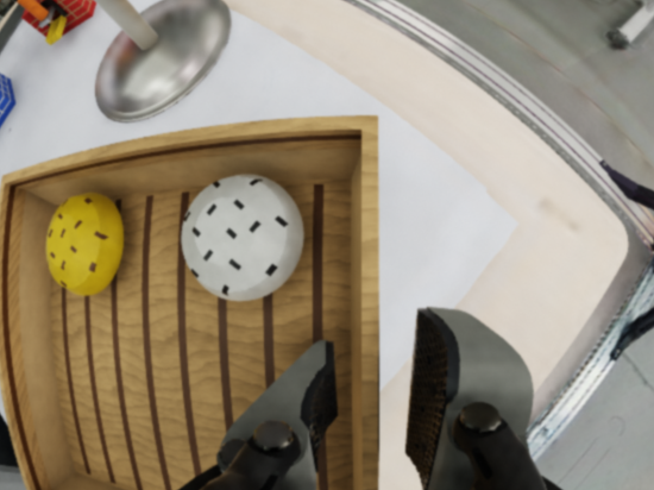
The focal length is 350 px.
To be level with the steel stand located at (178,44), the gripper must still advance 18.7 centimetres.
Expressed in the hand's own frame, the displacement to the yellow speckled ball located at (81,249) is 12.0 centimetres left, 3.5 centimetres up and 1.0 centimetres forward.
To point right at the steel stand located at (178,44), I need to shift 16.1 centimetres left and 14.8 centimetres up.
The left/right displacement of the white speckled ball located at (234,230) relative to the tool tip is 4.6 centimetres left.
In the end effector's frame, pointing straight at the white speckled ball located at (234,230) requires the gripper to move up.
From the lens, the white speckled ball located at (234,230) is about 10.9 centimetres away.
